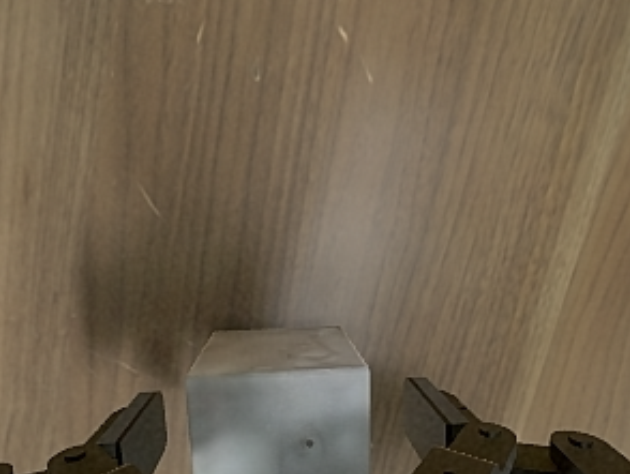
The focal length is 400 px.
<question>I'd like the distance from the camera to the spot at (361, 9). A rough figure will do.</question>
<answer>17 cm</answer>
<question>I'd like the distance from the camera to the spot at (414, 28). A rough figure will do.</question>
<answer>17 cm</answer>
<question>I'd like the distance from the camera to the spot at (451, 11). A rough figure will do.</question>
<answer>17 cm</answer>
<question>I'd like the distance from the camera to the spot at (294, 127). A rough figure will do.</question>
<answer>16 cm</answer>
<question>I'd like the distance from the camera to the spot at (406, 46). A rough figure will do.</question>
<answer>17 cm</answer>
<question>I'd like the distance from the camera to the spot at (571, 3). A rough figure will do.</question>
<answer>18 cm</answer>
